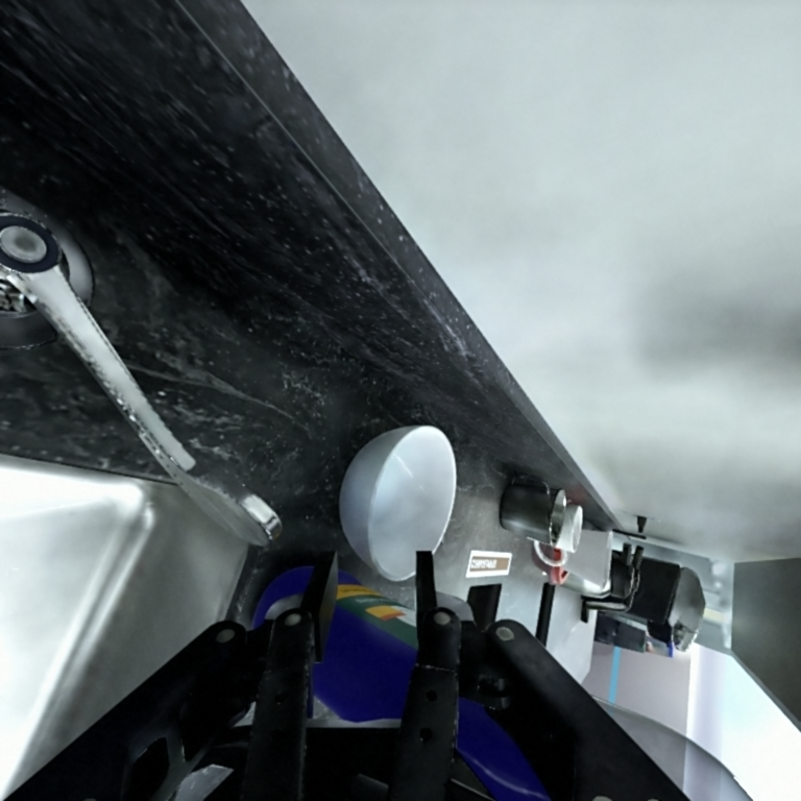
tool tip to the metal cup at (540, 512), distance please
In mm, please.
About 431 mm.
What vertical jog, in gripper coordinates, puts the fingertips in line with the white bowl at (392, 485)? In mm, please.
29 mm down.
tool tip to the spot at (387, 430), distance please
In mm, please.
About 171 mm.
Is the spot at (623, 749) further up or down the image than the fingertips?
Down.
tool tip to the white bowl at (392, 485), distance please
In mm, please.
About 164 mm.
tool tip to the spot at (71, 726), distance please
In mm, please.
About 292 mm.
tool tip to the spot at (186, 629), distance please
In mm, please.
About 177 mm.
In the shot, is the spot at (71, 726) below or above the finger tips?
Below.
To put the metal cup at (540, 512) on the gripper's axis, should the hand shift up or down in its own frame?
Down.
